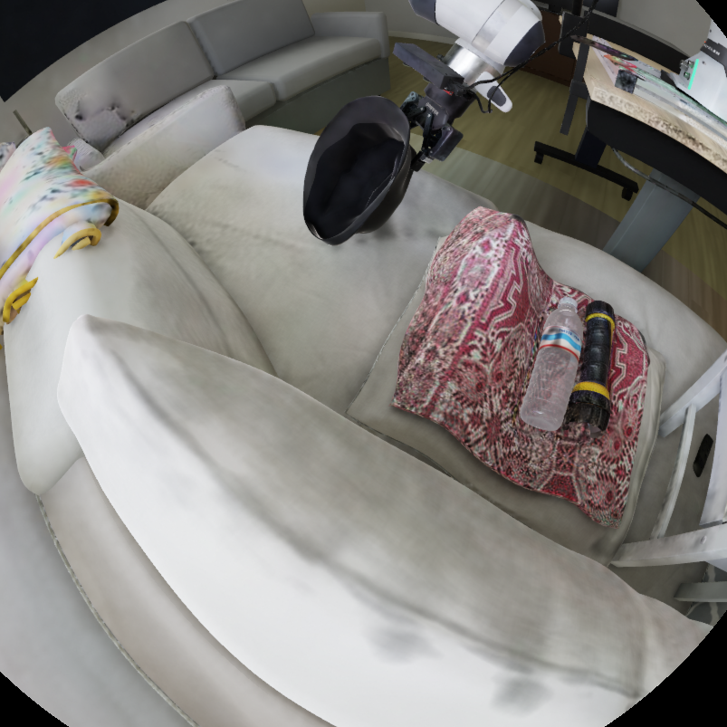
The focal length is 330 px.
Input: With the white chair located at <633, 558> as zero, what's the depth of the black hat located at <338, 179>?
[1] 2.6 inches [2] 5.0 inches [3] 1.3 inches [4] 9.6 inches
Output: 4
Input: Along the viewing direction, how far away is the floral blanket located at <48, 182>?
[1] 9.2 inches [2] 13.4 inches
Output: 2
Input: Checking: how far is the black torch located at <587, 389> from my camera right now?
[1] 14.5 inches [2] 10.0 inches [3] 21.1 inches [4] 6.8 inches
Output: 1
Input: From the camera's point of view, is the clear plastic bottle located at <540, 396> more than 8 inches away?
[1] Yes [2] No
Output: 1
